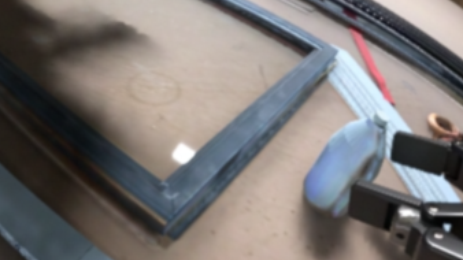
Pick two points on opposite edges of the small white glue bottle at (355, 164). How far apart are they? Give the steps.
Real size ≈ 3.5 cm
Edges: (326, 143), (374, 179)
Size in pixels = √((374 − 326)² + (179 − 143)²) = 60 px
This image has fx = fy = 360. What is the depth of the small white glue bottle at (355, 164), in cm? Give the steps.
Distance = focal length × real size / size in pixels = 360 × 3.5 / 60 = 21.0 cm
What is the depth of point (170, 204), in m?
0.185
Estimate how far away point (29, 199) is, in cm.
15.9
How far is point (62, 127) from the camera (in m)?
0.200
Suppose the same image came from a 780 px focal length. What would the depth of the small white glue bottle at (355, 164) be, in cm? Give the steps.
Distance = focal length × real size / size in pixels = 780 × 3.5 / 60 = 45.5 cm
